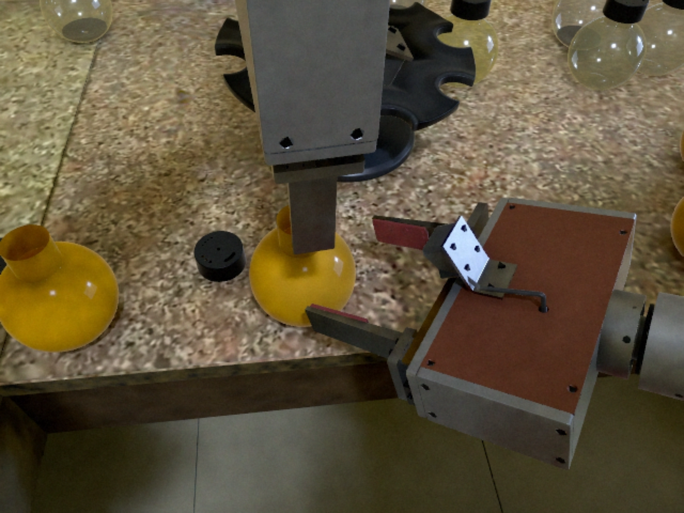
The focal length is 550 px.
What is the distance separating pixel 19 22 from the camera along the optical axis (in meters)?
0.732

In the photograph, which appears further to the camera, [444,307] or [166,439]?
[166,439]

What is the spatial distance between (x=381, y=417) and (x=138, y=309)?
0.859m

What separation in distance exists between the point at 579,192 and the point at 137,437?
1019 millimetres

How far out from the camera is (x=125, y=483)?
111.3 centimetres

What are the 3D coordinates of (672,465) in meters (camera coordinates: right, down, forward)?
(0.687, 0.434, 1.153)

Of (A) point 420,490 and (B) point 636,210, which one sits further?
(A) point 420,490

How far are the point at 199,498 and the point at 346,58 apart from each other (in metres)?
1.101

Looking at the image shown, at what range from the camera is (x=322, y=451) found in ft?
3.806

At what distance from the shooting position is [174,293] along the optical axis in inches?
18.04

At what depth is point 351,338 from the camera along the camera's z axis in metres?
0.348

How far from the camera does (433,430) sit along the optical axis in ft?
3.915

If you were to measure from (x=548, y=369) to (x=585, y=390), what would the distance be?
0.81 inches

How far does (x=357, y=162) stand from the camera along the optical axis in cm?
22.5

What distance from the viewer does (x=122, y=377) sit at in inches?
16.34

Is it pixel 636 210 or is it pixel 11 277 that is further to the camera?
pixel 636 210

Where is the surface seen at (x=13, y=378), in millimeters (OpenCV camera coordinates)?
(-241, 90, 407)
